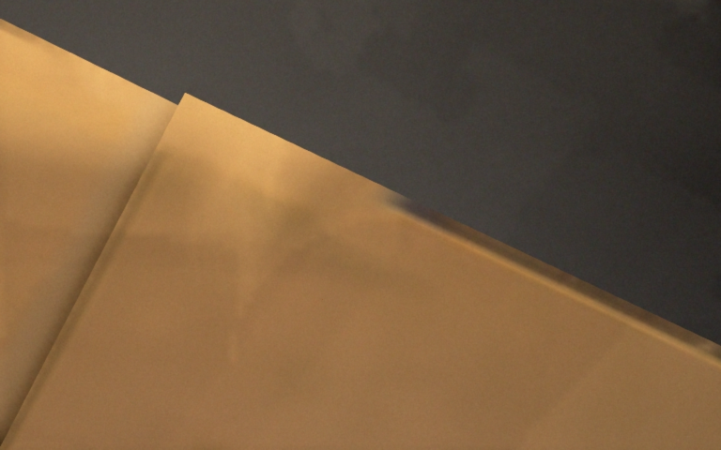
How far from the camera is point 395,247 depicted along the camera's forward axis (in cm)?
57.1

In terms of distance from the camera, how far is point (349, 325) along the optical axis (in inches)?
22.28

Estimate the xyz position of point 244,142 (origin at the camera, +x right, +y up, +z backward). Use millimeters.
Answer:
(-23, 16, -576)

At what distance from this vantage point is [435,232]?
573 mm

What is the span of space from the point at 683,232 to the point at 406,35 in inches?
5.44

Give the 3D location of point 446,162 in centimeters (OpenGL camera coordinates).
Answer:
(3.4, 2.5, -116.1)

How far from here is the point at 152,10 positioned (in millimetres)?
1174

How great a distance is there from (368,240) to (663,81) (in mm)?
621

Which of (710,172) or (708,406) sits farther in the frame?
(710,172)

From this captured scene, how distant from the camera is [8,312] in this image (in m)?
0.565

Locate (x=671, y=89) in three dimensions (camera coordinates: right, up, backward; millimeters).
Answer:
(127, 55, -1177)

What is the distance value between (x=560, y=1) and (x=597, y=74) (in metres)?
0.035

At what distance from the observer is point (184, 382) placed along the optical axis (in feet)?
1.838

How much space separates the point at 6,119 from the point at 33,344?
47 millimetres

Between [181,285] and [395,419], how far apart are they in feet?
0.163

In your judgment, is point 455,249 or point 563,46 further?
point 563,46

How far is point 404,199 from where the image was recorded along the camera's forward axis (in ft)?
1.885

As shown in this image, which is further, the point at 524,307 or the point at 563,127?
the point at 563,127

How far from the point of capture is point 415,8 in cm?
118.1

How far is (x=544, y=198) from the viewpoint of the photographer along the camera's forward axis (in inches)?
45.63

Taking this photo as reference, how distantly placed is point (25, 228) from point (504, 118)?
2.008 feet
